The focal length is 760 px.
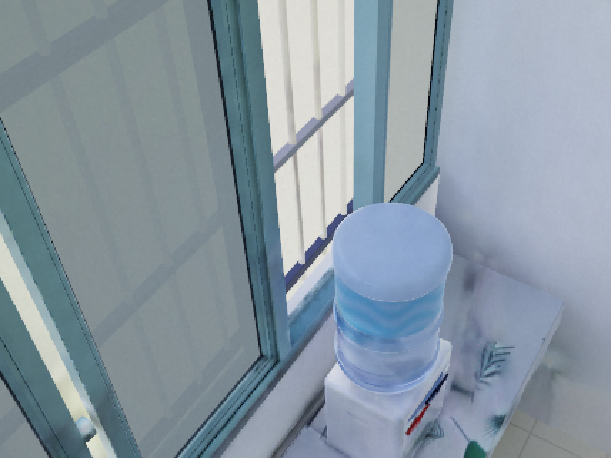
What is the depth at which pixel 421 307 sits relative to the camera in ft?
5.27

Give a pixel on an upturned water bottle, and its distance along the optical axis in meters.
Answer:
[373, 263], 1.570 meters

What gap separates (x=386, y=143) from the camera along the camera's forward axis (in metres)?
2.02

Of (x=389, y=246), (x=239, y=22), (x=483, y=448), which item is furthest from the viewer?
(x=483, y=448)

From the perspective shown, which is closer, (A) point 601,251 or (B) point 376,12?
(B) point 376,12

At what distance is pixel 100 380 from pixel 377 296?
0.56 m

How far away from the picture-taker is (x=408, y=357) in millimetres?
1723

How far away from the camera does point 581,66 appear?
6.347 ft

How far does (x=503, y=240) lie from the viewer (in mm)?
2495

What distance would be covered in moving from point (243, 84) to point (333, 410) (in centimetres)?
98.5

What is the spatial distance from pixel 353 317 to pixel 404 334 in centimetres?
12.0

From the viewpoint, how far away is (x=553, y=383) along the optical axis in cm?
282.0

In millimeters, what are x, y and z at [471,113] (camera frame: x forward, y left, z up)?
(2238, -496, 345)

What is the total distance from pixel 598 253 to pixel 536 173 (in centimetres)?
33.0

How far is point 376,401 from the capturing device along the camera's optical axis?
1.85 meters

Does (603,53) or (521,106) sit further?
(521,106)

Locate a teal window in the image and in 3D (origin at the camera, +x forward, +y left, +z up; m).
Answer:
[306, 318], at (2.042, -0.003, -0.242)

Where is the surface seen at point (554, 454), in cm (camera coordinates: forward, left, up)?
(291.6, -98.3, -89.1)

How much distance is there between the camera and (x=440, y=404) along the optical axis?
2162 millimetres
